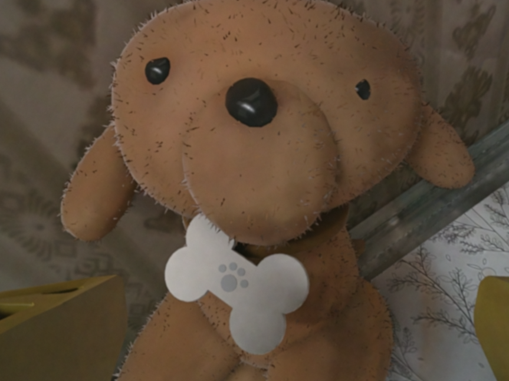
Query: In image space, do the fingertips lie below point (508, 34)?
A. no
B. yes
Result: B
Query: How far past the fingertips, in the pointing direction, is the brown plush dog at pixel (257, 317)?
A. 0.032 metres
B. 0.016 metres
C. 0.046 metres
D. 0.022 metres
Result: C
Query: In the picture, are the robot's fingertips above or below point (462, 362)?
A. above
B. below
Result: A
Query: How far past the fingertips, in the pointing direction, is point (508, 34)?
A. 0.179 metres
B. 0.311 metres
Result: B
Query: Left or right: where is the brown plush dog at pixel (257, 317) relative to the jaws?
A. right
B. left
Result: B
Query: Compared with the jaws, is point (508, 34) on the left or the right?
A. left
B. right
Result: B
